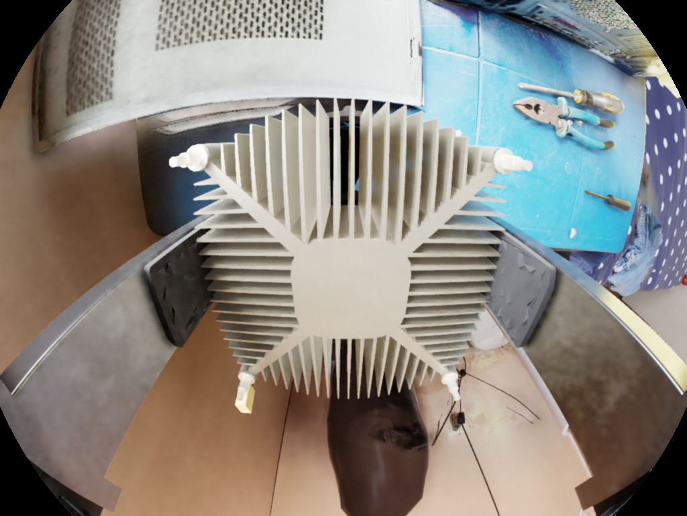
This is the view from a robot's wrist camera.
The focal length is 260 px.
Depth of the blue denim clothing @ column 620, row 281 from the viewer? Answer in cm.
44.8 centimetres
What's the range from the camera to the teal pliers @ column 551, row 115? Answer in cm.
18.6 centimetres
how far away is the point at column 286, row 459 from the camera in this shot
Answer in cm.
77.7 centimetres
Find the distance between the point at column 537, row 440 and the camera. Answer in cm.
72.1 centimetres
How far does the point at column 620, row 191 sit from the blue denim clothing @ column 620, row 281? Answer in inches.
19.5 inches
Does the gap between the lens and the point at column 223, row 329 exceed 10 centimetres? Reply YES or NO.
NO
